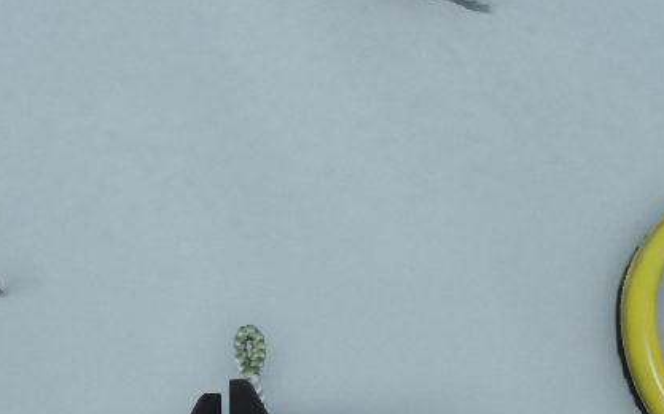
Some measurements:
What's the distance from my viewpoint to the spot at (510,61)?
Approximately 21.2 cm

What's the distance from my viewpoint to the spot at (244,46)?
Approximately 20.2 cm

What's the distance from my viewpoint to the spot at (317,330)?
Approximately 17.1 cm

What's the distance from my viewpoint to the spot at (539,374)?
Approximately 17.6 cm

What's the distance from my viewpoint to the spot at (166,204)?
Approximately 17.9 cm

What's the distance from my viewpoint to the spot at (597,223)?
Approximately 19.5 cm

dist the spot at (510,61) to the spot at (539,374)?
Approximately 9.2 cm

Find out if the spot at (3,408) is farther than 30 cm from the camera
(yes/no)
No

